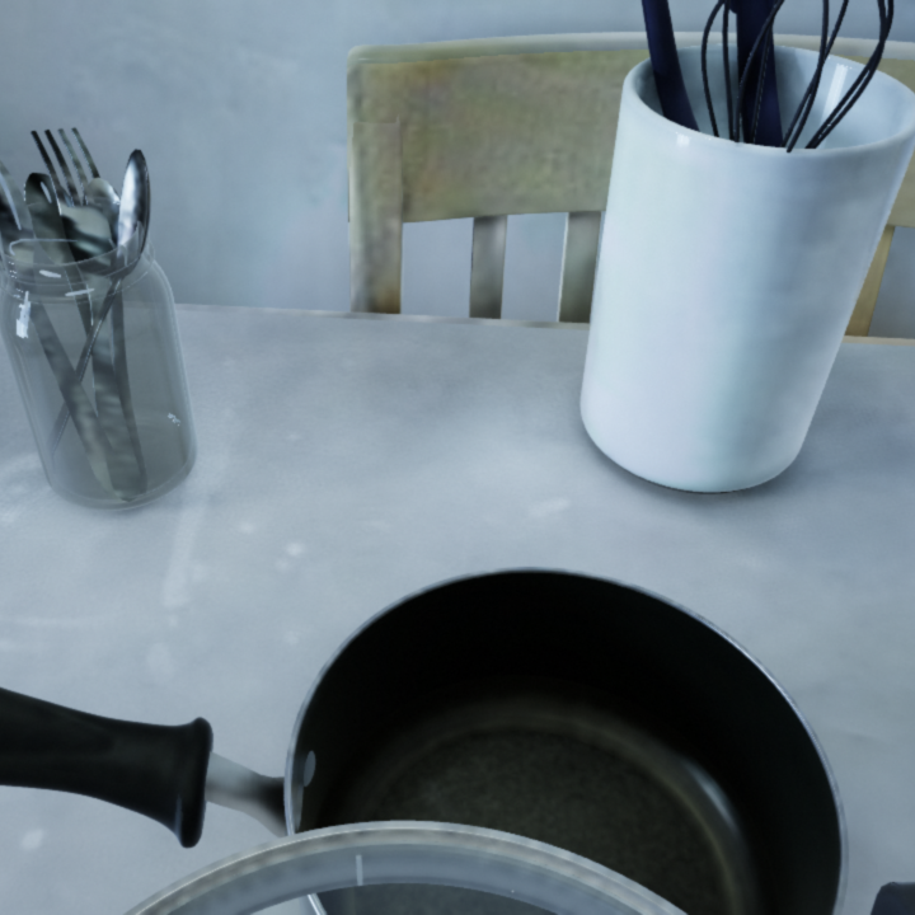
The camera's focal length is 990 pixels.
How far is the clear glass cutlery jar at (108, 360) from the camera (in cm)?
44.3
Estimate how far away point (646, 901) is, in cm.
19.7
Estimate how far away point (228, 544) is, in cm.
47.5
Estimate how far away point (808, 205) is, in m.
0.385
